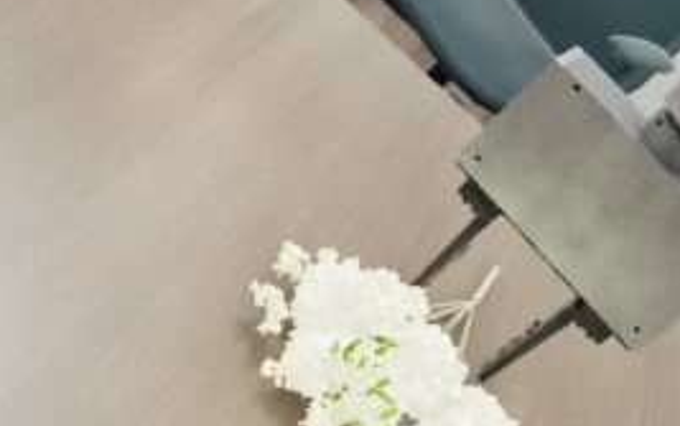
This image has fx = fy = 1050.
The distance from the camera to point [362, 322] is 579 millimetres.
The camera is separated from point [566, 14] by 2492 millimetres.
Relative to the camera, point [268, 213] sits at a depth of 682 millimetres.
Point [617, 6] appears at a camera distance of 2441 millimetres.
